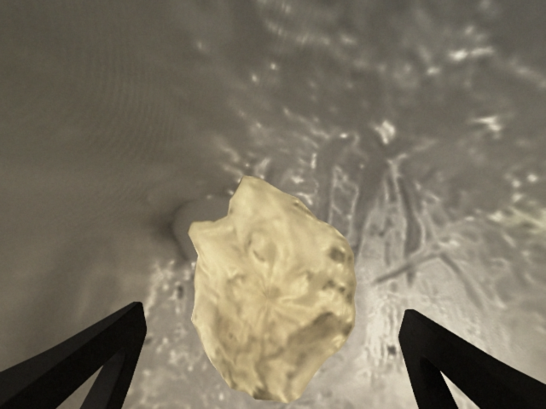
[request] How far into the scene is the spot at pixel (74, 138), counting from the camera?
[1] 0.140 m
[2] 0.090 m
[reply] 2
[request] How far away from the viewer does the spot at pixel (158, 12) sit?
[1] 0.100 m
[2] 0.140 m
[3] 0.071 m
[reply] 3
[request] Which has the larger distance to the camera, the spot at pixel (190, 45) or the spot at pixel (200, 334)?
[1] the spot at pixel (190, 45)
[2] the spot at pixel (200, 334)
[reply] 2
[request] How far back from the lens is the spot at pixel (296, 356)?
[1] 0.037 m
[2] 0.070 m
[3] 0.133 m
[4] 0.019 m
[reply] 3
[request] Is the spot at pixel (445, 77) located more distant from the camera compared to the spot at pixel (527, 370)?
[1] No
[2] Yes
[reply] 1
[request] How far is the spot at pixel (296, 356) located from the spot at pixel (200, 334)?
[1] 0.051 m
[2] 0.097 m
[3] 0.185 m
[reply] 1
